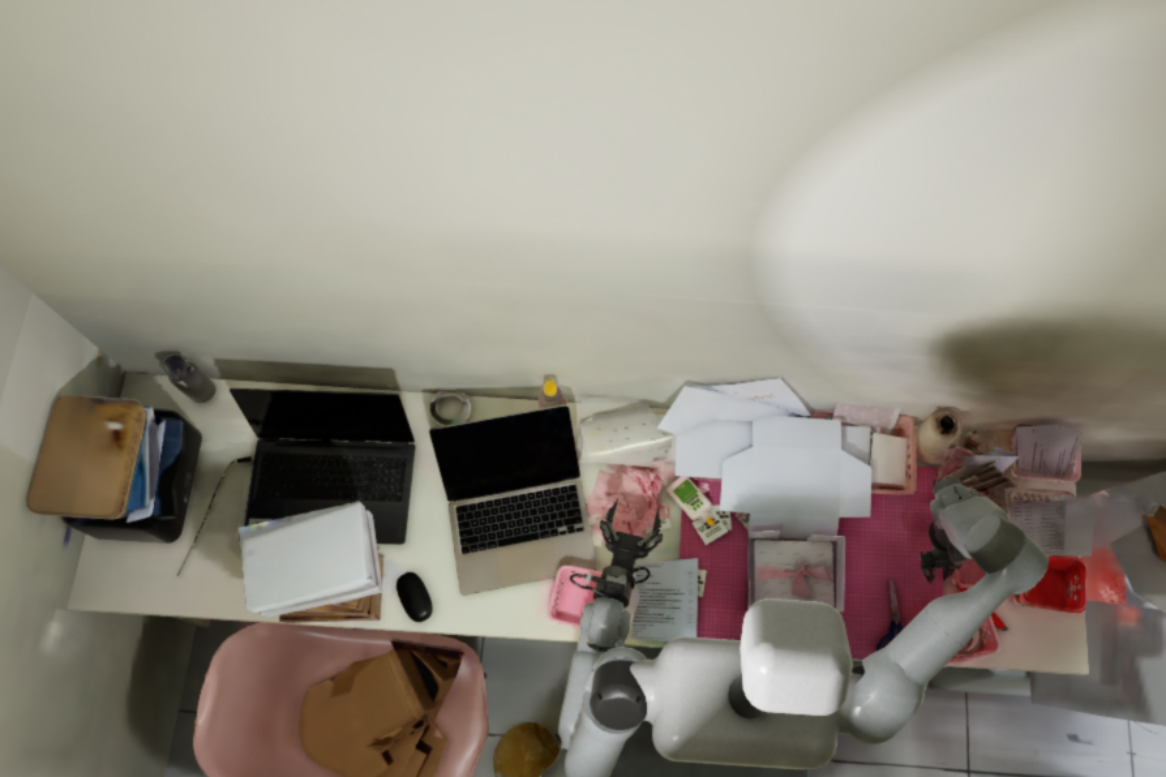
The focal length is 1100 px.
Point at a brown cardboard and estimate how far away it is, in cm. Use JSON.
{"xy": [389, 721], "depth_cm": 261.2}
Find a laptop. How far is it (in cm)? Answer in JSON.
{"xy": [527, 485], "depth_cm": 255.0}
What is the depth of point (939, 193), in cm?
164.6
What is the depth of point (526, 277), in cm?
200.2
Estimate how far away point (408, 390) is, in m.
2.628
